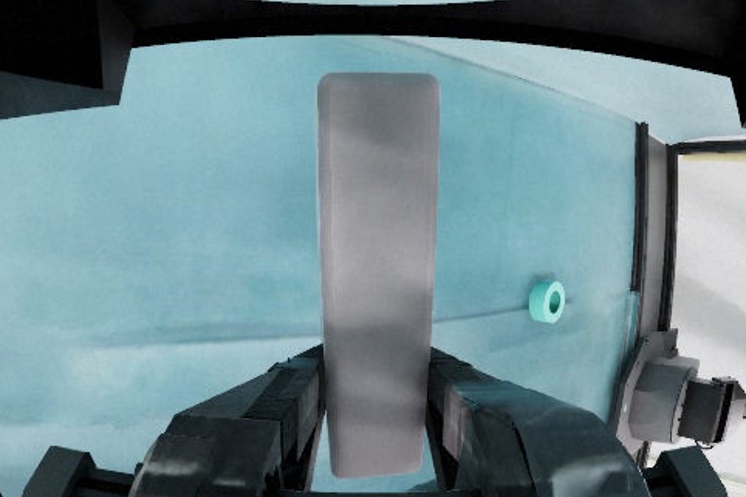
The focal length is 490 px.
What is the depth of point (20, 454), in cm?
21.0
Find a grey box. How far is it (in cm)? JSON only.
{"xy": [373, 157], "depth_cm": 12.3}
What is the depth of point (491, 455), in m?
0.087
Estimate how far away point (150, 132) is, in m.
0.253
